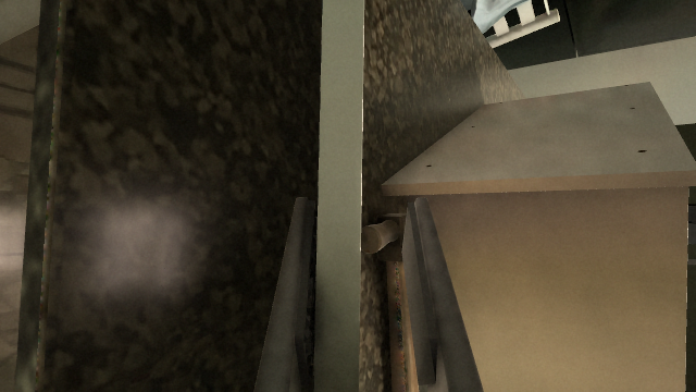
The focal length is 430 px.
Say the depth of pixel (78, 291).
A. 103.9 centimetres
B. 18.7 centimetres
C. 58.7 centimetres
D. 33.2 centimetres
Answer:
B.
What's the distance to pixel (51, 86) from the camera position?
A. 18.5 centimetres
B. 26.8 centimetres
C. 39.0 centimetres
Answer:
A.
Let me know the depth of pixel (373, 391).
A. 10.7 centimetres
B. 40.8 centimetres
C. 20.9 centimetres
Answer:
B.
How far is pixel (315, 376) from where the picture was taken?
A. 11.5 centimetres
B. 21.8 centimetres
Answer:
A.
Between pixel (103, 258) and pixel (484, 230), which is at greater depth?
A. pixel (484, 230)
B. pixel (103, 258)
Answer:
A.
Please give distance of pixel (484, 230) from pixel (51, 86).
A. 38.8 centimetres
B. 22.2 centimetres
C. 67.7 centimetres
Answer:
A.
